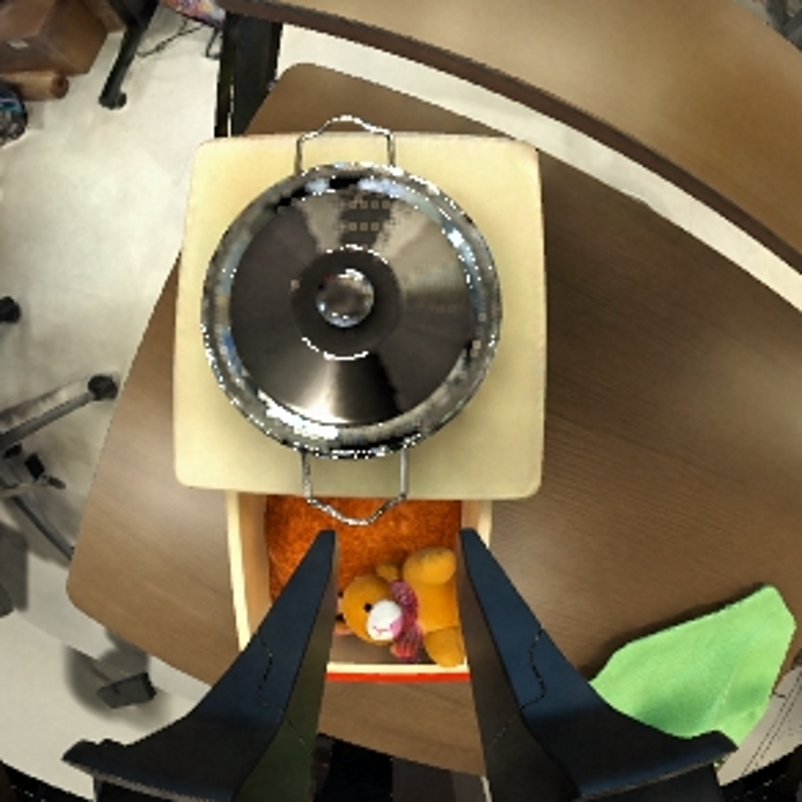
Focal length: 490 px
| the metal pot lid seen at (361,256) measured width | 9.6 cm |
